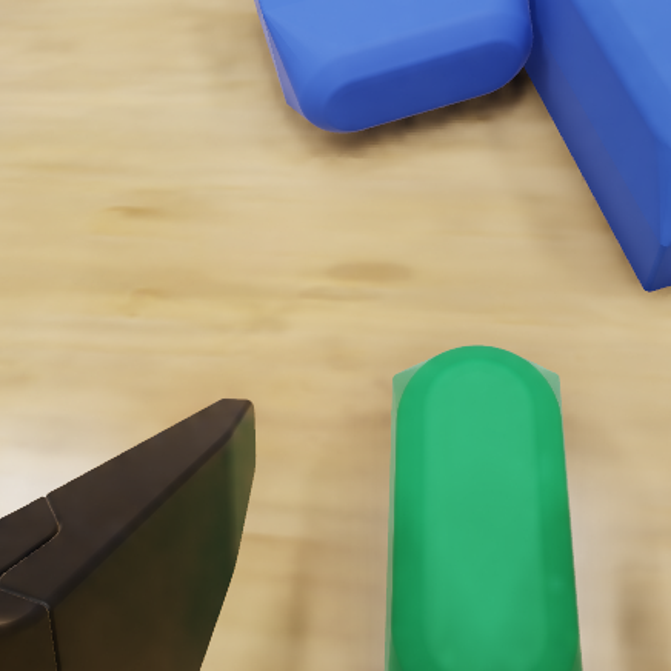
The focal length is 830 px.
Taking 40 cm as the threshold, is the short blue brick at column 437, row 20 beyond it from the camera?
no
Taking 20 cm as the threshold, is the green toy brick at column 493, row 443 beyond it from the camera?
no
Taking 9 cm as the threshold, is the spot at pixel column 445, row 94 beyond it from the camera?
yes
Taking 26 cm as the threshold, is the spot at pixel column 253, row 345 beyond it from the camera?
no
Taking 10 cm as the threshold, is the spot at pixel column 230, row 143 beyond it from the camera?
yes
